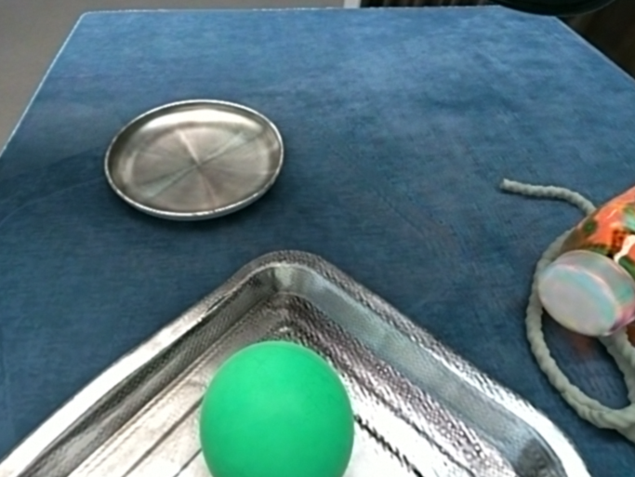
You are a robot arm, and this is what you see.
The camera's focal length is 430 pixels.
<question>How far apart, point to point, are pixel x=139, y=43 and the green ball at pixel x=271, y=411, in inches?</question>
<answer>Straight line: 17.6 inches.</answer>
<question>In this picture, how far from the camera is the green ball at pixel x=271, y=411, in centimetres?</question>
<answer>The depth is 15.8 centimetres.</answer>
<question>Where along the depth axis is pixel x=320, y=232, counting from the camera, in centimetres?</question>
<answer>Roughly 29.7 centimetres.</answer>
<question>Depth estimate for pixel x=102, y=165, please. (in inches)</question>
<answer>Close to 12.5 inches.</answer>
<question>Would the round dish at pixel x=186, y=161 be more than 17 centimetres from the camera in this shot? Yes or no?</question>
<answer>Yes.</answer>
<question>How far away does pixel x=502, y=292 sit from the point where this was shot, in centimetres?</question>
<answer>28.2 centimetres or so.</answer>
